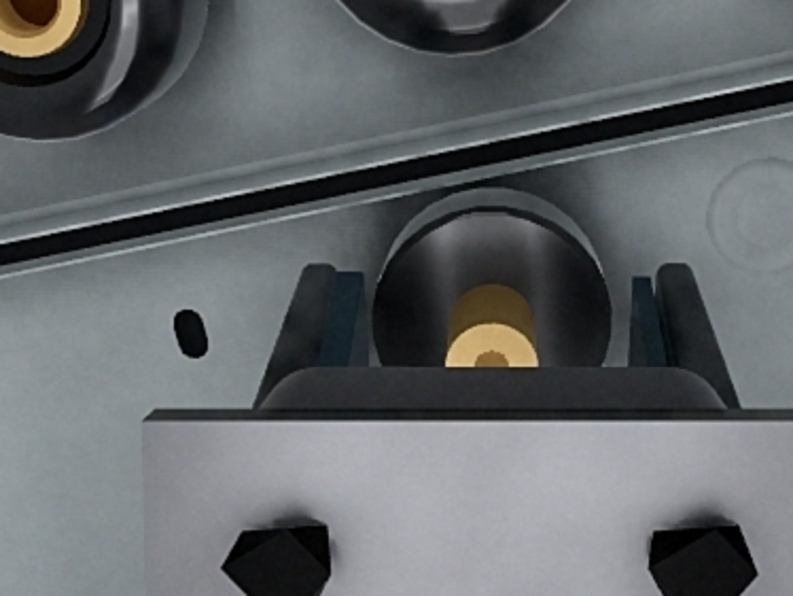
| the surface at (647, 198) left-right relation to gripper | right |
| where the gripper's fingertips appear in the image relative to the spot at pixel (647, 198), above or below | below |
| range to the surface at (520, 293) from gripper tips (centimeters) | 2.0 |
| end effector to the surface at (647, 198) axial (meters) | 0.038 |
